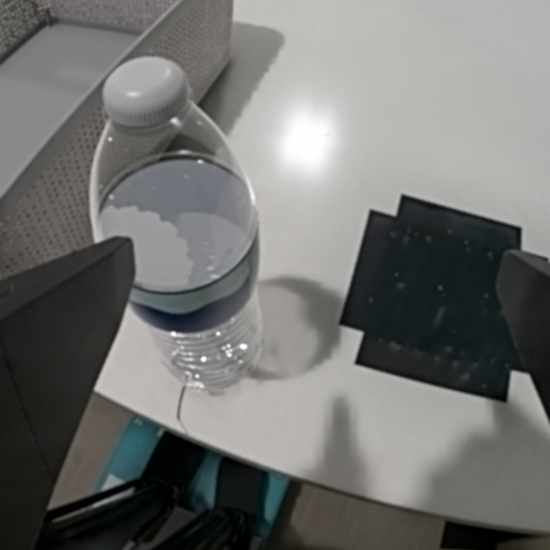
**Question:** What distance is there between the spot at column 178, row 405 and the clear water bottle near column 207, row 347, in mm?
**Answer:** About 81 mm.

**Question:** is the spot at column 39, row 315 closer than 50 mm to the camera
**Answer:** No.

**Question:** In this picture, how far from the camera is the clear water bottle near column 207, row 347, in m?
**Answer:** About 0.224 m.

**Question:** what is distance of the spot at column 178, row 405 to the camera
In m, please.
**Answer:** About 0.285 m.

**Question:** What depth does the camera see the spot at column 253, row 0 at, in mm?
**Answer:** About 526 mm.

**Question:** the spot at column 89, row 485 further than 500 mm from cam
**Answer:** Yes.

